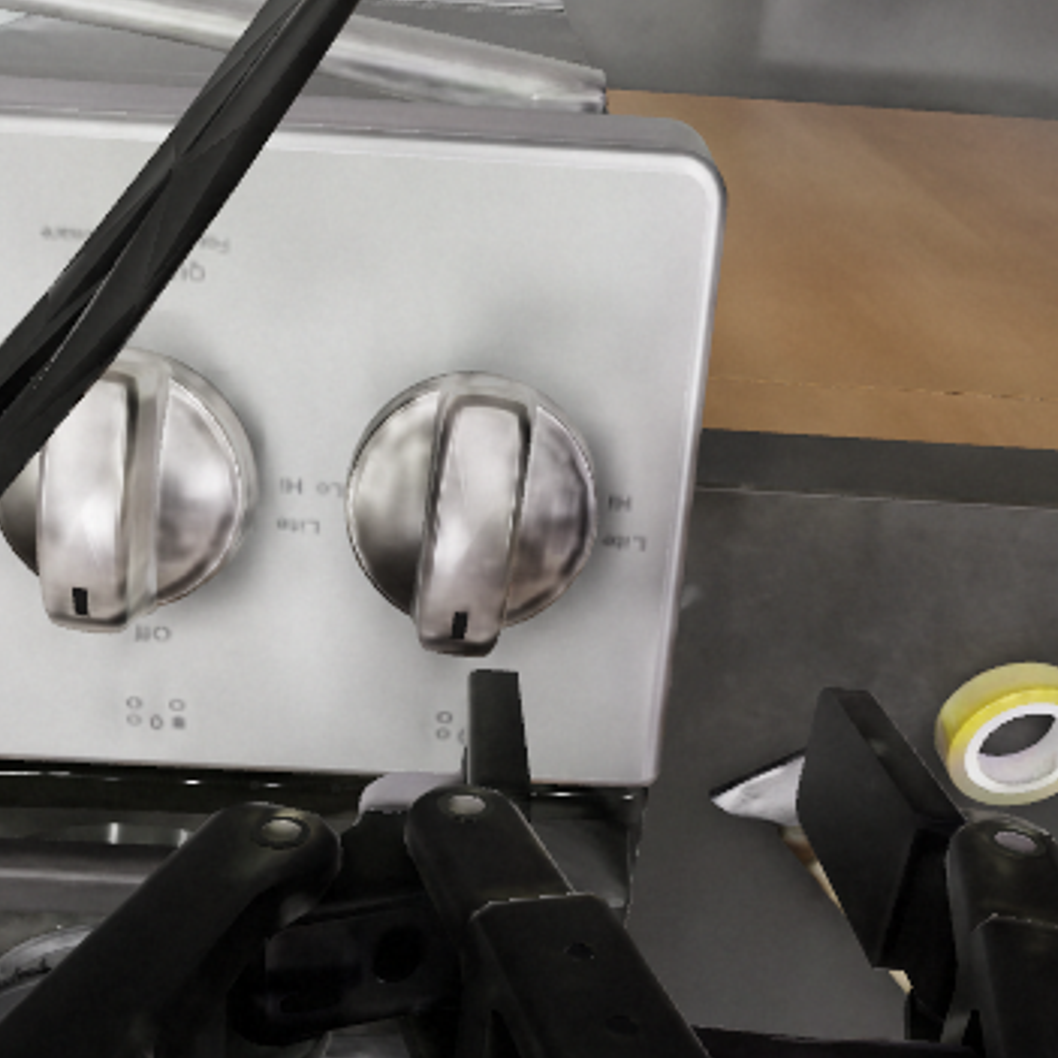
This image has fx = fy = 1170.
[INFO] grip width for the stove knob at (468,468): 5.1 cm
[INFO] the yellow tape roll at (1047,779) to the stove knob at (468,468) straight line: 24.1 cm
